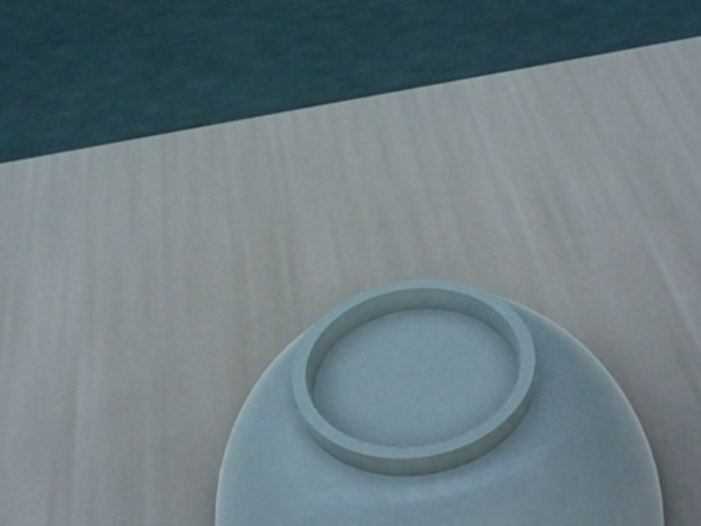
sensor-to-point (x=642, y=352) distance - 34 cm
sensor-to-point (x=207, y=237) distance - 41 cm
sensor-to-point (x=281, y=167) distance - 43 cm
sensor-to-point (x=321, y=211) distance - 41 cm
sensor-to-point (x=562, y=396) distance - 27 cm
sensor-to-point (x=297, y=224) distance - 40 cm
